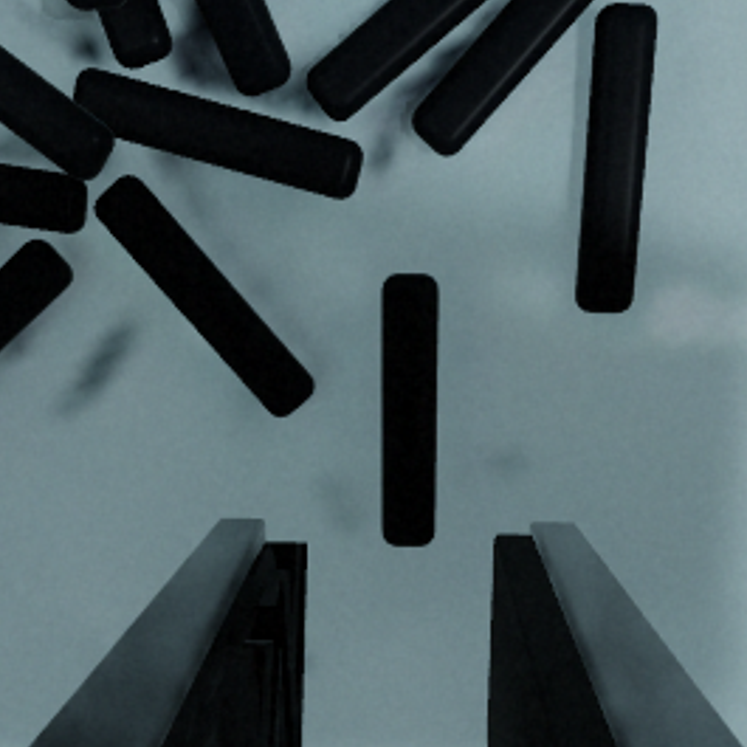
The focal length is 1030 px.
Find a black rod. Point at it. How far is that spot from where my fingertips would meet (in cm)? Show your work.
Where the fingertips would meet: at (395, 637), depth ≈ 8.7 cm
Black rod: at (407, 342), depth ≈ 9.5 cm
Ahead = object depth − fingertip depth = 9.5 − 8.7 = 0.8 cm
Right of the fingertips ≈ 0.1 cm
Down from the fingertips ≈ -2.6 cm
Straight-line distance = √(ahead² + right² + down²) = √(0.8² + 0.1² + (-2.6)²) = 2.7 cm
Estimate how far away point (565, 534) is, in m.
0.08
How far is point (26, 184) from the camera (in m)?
0.09
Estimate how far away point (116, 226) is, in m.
0.09
